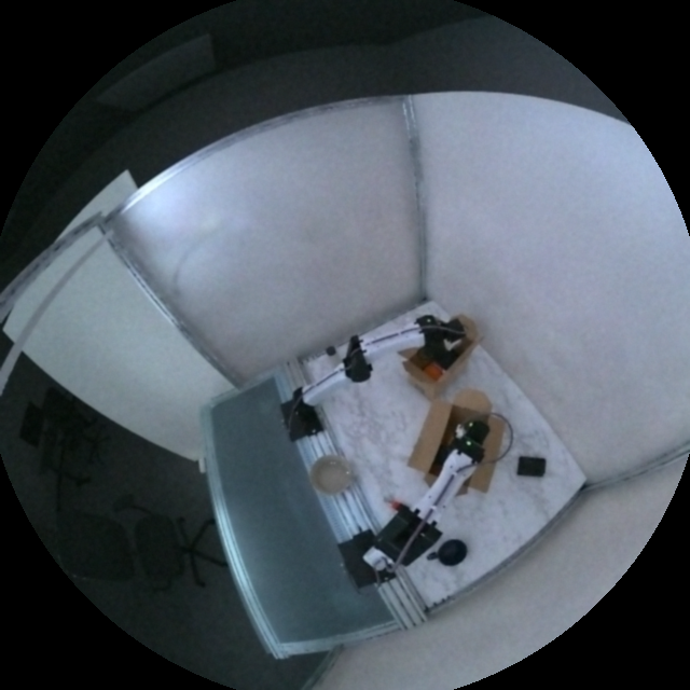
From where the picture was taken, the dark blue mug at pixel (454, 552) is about 21.2 inches away.
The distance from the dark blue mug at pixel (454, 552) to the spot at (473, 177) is 45.7 inches.
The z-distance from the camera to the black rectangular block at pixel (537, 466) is 24.0 inches.
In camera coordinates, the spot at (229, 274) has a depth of 30.4 inches.
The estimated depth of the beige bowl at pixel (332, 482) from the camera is 30.7 inches.
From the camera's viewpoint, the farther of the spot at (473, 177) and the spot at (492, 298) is the spot at (492, 298).
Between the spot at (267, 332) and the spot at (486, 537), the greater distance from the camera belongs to the spot at (267, 332).
